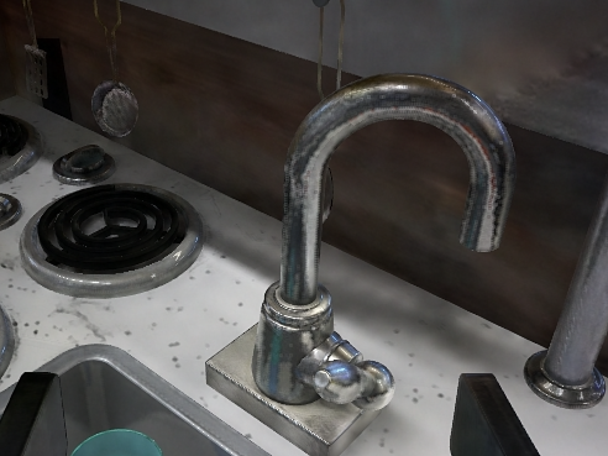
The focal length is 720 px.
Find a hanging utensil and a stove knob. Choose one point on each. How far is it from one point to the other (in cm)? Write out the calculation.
Hanging utensil: pixel (111, 114), depth: about 54.3 cm
Stove knob: pixel (89, 163), depth: about 60.7 cm
Difference across the image: about 4.1 cm
Depth difference = 60.7 - 54.3 = 6.4 cm
Distance = sqrt(difference across the image^2 + depth difference^2) = sqrt(4.1^2 + 6.4^2) = 7.6 cm
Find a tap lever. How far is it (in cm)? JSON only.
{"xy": [340, 382], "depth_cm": 31.0}
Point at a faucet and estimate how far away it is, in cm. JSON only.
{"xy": [375, 100], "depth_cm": 28.8}
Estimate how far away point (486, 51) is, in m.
0.356
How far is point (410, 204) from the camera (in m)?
0.464
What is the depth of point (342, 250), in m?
0.526
